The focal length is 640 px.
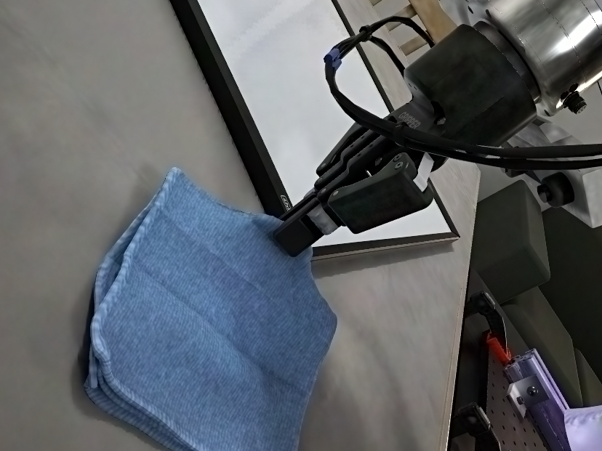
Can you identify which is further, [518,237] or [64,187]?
[518,237]

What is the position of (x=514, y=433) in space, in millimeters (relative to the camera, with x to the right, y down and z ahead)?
(260, 254, 769)

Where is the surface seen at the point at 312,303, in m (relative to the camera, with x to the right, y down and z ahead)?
(0.008, 0.052, 0.432)

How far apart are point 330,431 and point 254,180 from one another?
0.679 feet

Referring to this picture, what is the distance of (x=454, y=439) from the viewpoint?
2.173ft

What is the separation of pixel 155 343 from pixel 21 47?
7.84 inches

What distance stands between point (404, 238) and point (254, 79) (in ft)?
0.802

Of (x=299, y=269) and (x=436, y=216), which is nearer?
(x=299, y=269)

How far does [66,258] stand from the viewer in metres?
0.345

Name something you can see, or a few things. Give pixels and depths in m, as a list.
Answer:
- blue towel [176,343]: 0.352 m

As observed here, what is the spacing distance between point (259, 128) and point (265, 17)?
20.2 centimetres

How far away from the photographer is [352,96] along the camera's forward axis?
81.1 centimetres

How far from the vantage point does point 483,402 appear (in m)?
0.749

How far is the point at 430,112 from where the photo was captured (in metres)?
0.378

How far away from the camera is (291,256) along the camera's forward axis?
0.410 m

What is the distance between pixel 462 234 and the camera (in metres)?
0.958

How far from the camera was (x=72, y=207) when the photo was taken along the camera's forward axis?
1.200 ft

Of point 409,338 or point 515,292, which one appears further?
point 515,292
